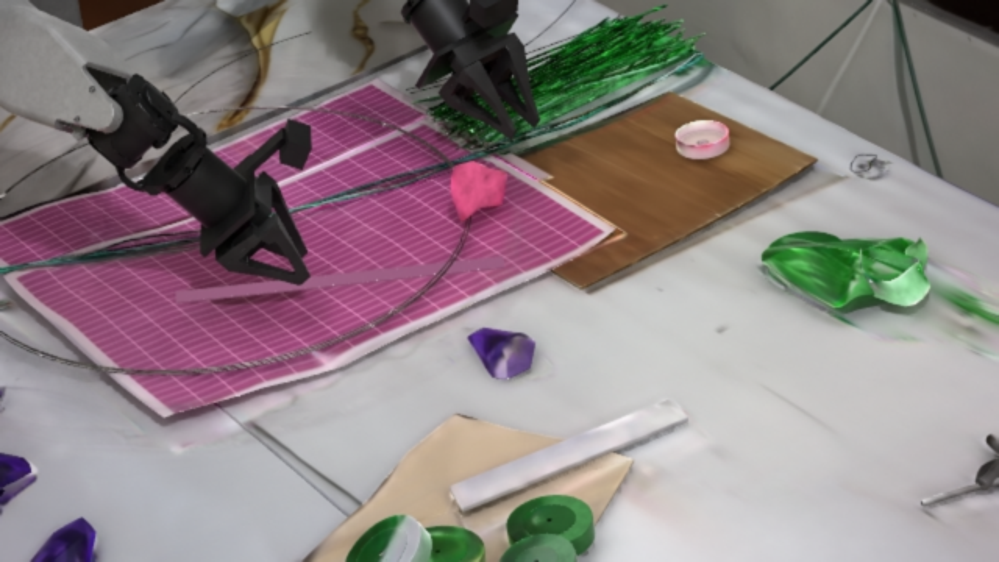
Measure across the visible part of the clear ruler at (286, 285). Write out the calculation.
Real span ~ 25.3 cm
Edge pixels: (176, 297), (446, 268)
Apparent span = sqrt((446 - 176)**2 + (297 - 268)**2) = 272 px
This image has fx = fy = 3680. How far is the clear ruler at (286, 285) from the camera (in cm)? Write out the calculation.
Depth = focal length * real span / apparent span = 3680 * 25.3 / 272 = 342.3 cm
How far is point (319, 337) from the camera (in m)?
3.370
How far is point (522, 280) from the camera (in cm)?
341.9
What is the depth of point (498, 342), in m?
3.314
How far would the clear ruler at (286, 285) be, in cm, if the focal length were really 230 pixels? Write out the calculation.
Depth = focal length * real span / apparent span = 230 * 25.3 / 272 = 21.4 cm
